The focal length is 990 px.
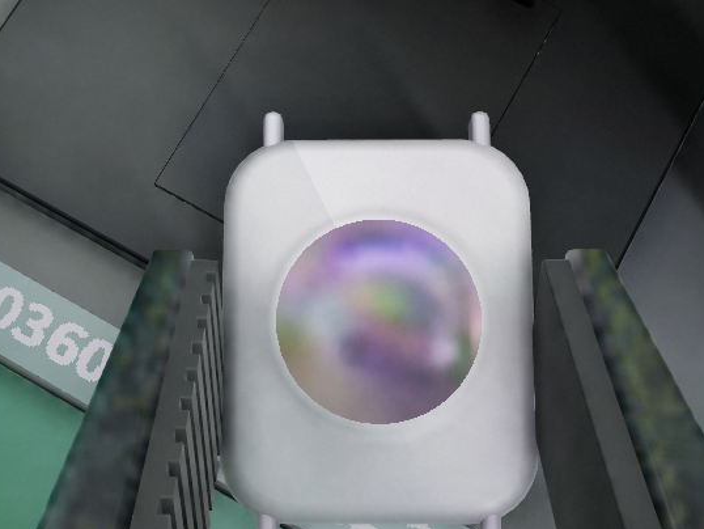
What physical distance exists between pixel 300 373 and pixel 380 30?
0.201 ft

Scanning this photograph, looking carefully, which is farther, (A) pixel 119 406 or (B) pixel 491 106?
(B) pixel 491 106

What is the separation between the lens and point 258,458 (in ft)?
0.376

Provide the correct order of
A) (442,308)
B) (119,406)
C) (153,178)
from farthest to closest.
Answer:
(153,178) > (442,308) > (119,406)

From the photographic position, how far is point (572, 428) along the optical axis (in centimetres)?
9.8

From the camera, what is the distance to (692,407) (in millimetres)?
149

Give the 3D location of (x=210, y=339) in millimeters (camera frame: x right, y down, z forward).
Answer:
(-15, 8, 106)

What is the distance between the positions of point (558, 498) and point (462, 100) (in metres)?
0.066

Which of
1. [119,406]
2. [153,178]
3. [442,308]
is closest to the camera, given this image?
[119,406]

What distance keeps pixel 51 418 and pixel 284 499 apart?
0.069m

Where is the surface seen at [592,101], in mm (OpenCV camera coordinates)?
(36, -24, 149)

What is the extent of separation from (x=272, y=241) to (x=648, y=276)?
0.066m

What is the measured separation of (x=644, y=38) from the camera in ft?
0.497

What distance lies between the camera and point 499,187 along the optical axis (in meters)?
0.121

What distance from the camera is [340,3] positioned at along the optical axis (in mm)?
152

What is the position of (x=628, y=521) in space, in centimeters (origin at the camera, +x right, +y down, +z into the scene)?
(2.3, 2.1, 8.1)

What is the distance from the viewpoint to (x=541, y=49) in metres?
0.151

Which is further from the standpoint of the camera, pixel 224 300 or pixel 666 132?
pixel 666 132

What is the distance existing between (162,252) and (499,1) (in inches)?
2.78

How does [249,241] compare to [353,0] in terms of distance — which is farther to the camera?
[353,0]

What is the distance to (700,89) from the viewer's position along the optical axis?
0.491ft

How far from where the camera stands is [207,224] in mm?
144
